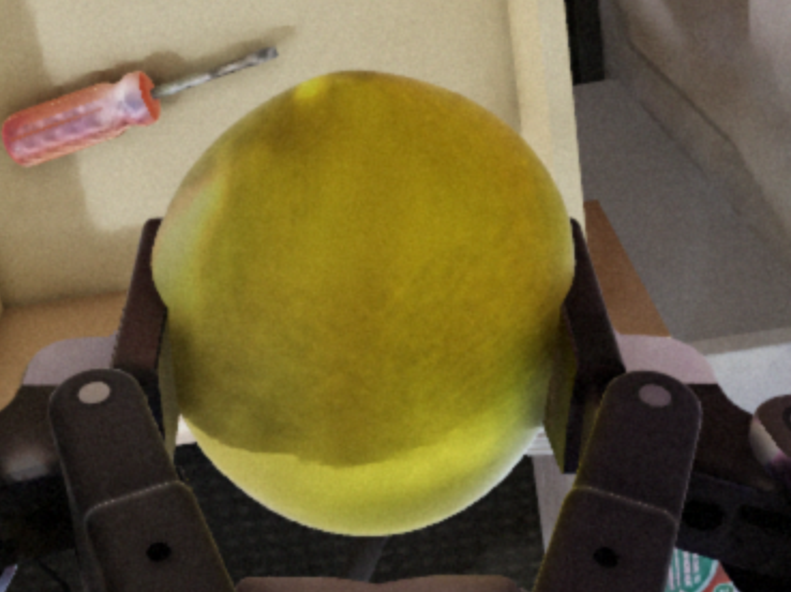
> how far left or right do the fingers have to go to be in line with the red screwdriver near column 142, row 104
0.095 m left
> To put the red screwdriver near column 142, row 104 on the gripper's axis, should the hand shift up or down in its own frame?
down
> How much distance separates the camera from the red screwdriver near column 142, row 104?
0.529 m
